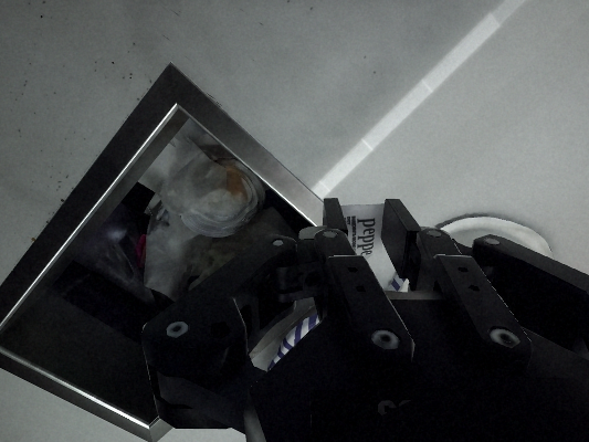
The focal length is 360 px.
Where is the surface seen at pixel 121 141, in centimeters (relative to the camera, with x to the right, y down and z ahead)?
(-11.0, -5.0, 23.4)

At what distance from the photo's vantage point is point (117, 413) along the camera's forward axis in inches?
13.16

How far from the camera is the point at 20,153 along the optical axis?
0.238 metres

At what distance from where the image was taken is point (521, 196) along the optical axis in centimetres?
25.5

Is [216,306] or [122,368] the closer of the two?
[216,306]

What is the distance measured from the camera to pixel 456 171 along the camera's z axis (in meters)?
0.247

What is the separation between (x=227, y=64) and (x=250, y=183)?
8.35 inches

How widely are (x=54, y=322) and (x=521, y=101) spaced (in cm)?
43.0

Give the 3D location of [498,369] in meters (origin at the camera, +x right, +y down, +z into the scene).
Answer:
(0.042, 0.030, 0.072)

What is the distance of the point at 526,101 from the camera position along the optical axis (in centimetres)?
22.8

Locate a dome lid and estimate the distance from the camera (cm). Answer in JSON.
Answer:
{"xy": [248, 197], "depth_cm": 43.7}

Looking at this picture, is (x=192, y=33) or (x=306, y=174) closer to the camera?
(x=192, y=33)

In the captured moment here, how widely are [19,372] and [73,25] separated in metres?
0.280

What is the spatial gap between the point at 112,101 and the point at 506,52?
9.60 inches

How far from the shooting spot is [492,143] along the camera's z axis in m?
0.239

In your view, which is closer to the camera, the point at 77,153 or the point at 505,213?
the point at 77,153

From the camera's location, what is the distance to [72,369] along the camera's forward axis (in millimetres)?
331

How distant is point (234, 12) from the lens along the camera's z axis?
0.206 metres
